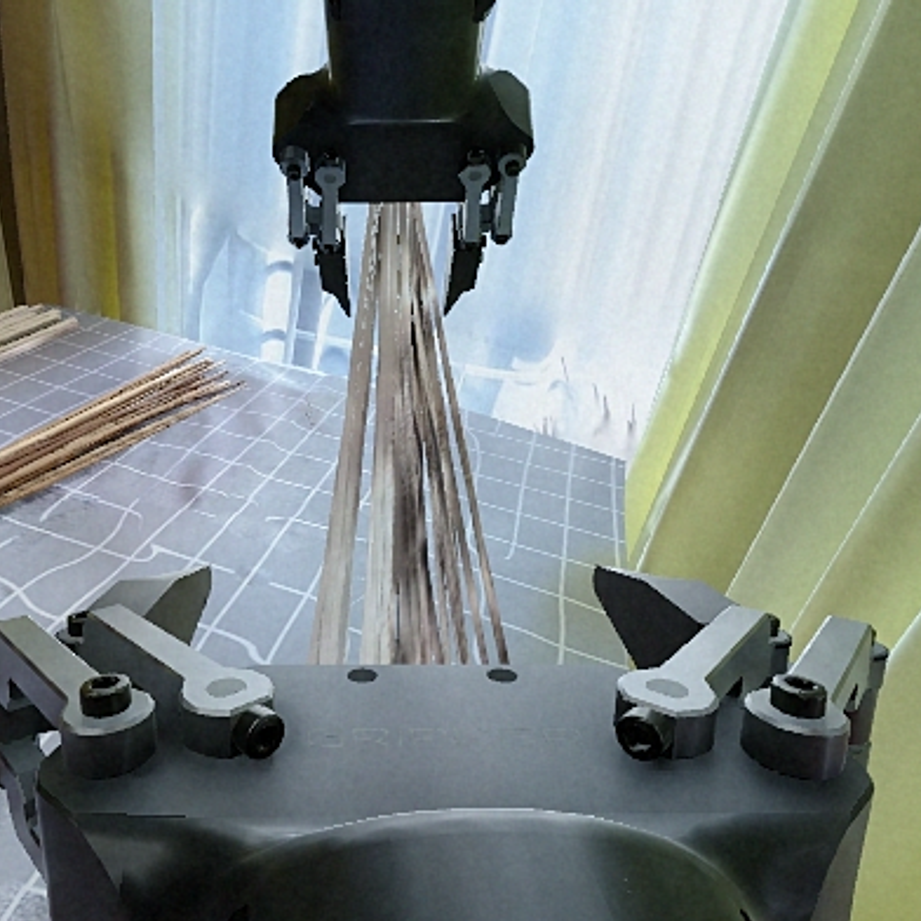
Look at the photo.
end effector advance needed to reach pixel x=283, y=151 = 75 mm
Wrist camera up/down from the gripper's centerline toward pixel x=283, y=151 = Up
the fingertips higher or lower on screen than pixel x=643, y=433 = Lower
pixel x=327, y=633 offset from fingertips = Left: 22 mm, then down: 38 mm, then forward: 37 mm
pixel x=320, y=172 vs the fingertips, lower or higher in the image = Higher
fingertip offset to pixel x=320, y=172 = Left: 25 mm, then up: 120 mm, then forward: 77 mm
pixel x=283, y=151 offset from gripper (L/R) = Left: 38 mm
